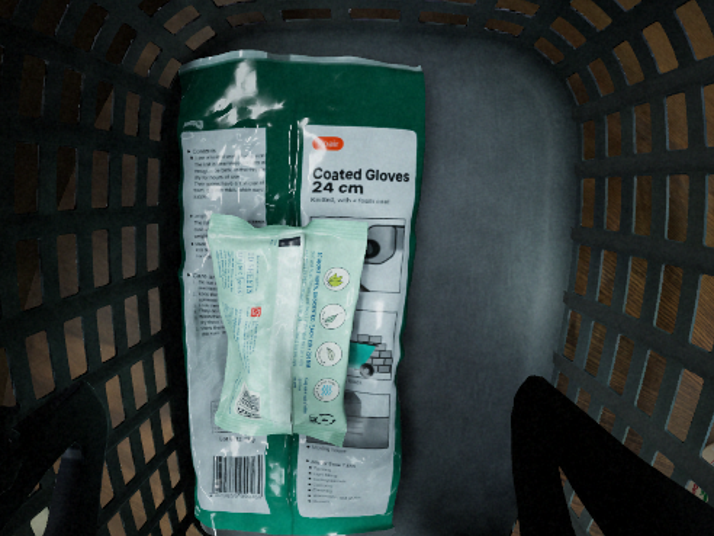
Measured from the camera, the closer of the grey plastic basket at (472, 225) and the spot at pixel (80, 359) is the grey plastic basket at (472, 225).
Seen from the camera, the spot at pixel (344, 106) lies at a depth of 20.7 cm.
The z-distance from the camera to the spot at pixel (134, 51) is 16.2 cm.
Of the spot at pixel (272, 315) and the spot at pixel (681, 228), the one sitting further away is the spot at pixel (681, 228).
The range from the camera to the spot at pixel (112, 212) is 17.1 cm.
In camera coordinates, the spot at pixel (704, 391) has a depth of 11.2 cm.
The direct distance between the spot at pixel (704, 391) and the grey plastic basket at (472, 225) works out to 15.0 cm.
